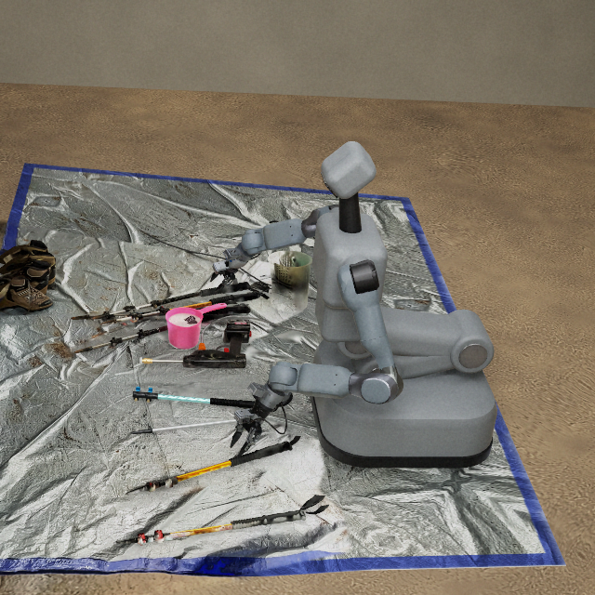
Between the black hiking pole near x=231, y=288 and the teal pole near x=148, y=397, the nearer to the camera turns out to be the teal pole.
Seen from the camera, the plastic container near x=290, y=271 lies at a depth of 459 centimetres.
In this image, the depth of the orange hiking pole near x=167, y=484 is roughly 362 centimetres.
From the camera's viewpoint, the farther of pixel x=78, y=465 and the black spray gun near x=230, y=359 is the black spray gun near x=230, y=359.
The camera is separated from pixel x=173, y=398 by 404 centimetres.
